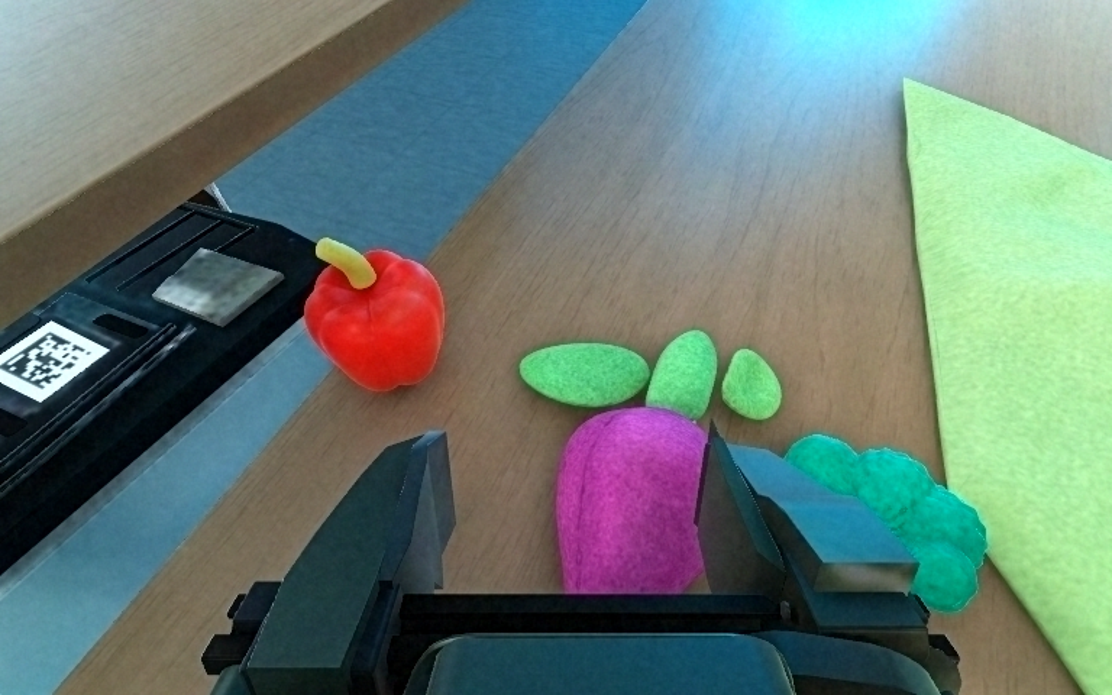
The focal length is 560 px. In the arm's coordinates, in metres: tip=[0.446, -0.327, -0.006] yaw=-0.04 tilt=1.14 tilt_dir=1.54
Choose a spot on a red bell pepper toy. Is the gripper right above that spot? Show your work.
Red bell pepper toy: pixel (367, 329)
Where the gripper would land: (573, 558)
Offset right in the picture ≈ -0.066 m
Offset up in the picture ≈ 0.065 m
Picture right, in the arm's axes = (cos(yaw), sin(yaw)) = (cos(-0.04), sin(-0.04)) = (0.999, -0.040)
Picture up, in the arm's axes = (-sin(yaw), cos(yaw)) = (0.040, 0.999)
Move = offset right × picture right + offset up × picture up = -0.066 × (0.999, -0.040) + 0.065 × (0.040, 0.999) = (-0.063, 0.068) m
Goal = tip + move = (0.446, -0.327) + (-0.063, 0.068) = (0.383, -0.259) m
Length of the move = √((-0.063)² + 0.068²) = 0.093 m
Lined up (within 0.02 m)? 0.093 ≥ 0.02, so no
